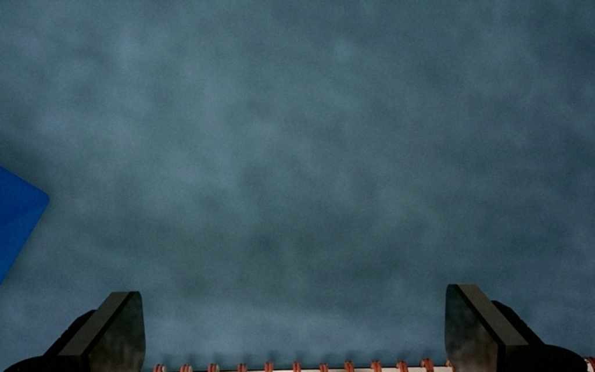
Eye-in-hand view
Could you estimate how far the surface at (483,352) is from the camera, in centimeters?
11.7
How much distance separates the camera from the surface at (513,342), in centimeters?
10.9
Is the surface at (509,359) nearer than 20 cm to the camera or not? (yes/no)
yes
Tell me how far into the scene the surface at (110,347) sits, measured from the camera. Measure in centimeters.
12.0
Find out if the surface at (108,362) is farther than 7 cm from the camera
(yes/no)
yes
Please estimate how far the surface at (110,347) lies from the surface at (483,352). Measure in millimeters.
85
